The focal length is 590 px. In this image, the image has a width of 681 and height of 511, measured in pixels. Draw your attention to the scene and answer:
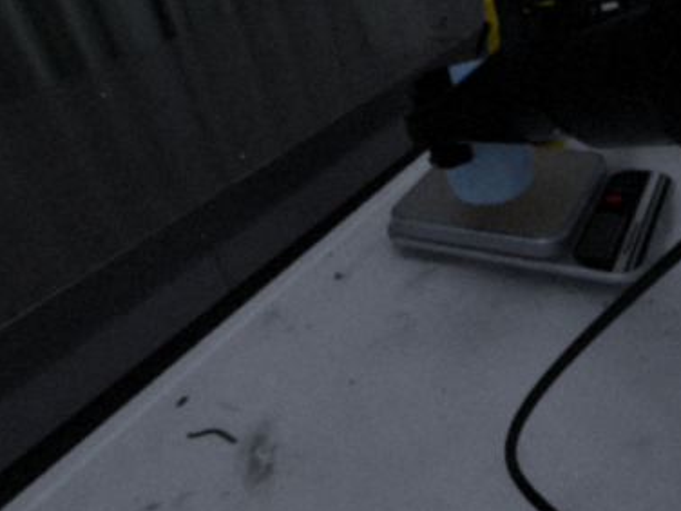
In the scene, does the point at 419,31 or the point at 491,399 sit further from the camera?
the point at 419,31

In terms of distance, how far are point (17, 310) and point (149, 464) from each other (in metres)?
0.118

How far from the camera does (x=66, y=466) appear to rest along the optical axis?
39.8 cm

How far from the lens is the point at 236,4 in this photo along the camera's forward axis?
3.659 feet

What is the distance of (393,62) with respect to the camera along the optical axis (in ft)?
2.015

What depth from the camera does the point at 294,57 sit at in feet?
2.396

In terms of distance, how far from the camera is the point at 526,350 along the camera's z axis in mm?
367

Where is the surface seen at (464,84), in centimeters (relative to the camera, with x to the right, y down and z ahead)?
(6.6, -9.1, 29.4)

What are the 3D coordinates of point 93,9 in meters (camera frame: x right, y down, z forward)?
(-0.394, -0.402, 0.960)

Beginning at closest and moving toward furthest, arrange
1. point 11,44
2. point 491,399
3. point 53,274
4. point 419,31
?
point 491,399, point 53,274, point 419,31, point 11,44

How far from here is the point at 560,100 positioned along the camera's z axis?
0.240 metres

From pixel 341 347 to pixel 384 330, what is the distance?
0.031 m

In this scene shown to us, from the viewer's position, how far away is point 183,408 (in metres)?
0.413

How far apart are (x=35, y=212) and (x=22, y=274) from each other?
0.102 meters

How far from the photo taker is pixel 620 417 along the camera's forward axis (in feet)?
1.021

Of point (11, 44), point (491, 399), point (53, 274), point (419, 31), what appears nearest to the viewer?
point (491, 399)

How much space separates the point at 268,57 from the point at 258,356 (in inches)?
18.33

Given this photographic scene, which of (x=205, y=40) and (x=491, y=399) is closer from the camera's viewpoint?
(x=491, y=399)

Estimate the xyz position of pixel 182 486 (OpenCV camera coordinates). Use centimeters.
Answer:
(-8.4, 12.4, 36.3)

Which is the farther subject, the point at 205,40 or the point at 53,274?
the point at 205,40

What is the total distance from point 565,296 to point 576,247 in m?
0.036

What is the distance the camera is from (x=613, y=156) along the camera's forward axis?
1.718ft

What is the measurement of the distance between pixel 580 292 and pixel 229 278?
271 mm
